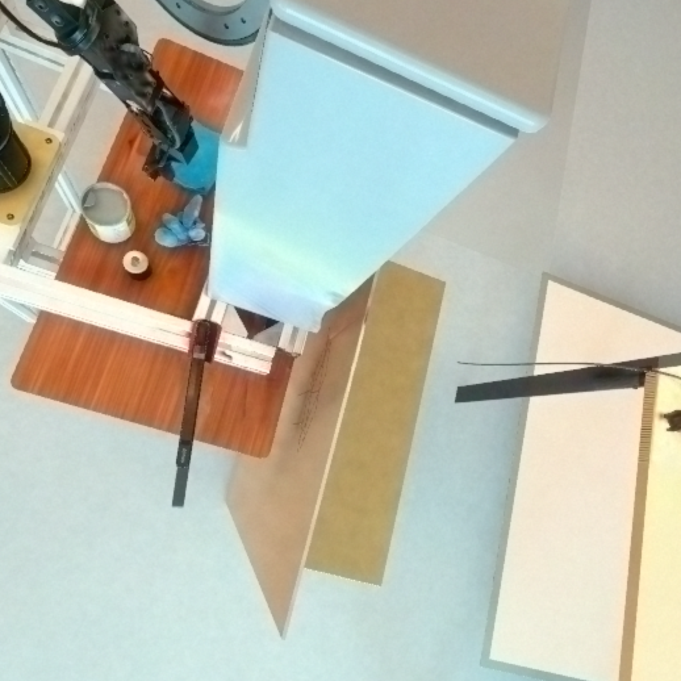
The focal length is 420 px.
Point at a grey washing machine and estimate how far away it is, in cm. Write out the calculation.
Pixel: (349, 38)
Edge pixels: (260, 28), (543, 126)
Size in pixels = √((543 − 260)² + (126 − 28)²) = 299 px
Physical size ≈ 13.9 cm
Depth = focal length × physical size ÷ size in pixels = 420 × 13.9 ÷ 299 = 19.5 cm
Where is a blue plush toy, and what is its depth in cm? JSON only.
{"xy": [188, 221], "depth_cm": 61.4}
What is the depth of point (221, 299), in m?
0.590
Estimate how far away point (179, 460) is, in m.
0.530
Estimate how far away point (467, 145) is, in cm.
21.8
